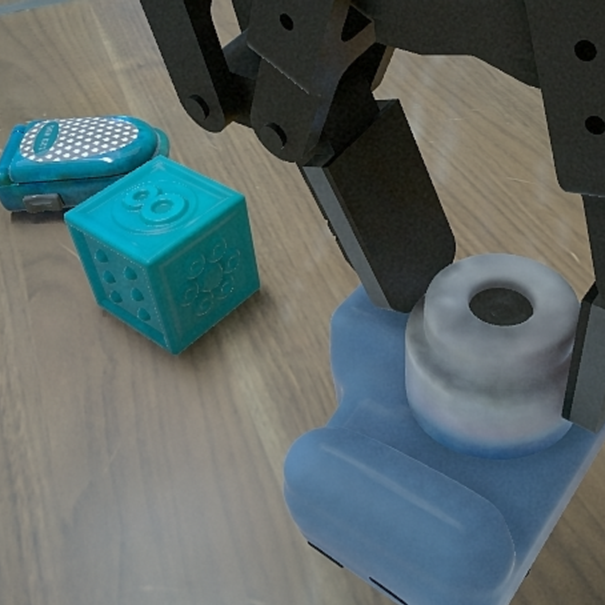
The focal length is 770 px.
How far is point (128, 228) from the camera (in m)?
0.311
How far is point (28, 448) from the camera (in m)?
0.302
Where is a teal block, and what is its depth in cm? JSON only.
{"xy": [191, 277], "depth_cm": 31.6}
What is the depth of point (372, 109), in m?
0.141
